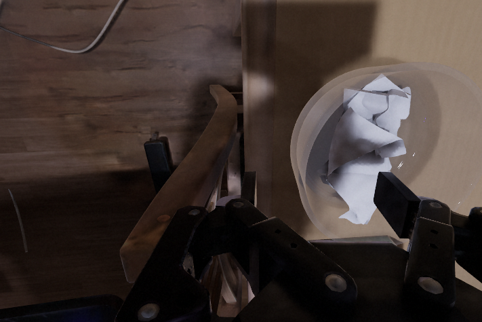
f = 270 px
How deep is point x=246, y=91 relative to the fingertips, in the gripper's pointing direction, in cm? Just the number.

9.4

so is point x=246, y=91 left of the tool tip or what
Yes or no?

yes

Is point x=235, y=120 to your left, gripper-wise? Yes or no?

yes

Would moving the gripper 73 cm in its pointing direction leave it still before point x=235, y=120? Yes or no?

no

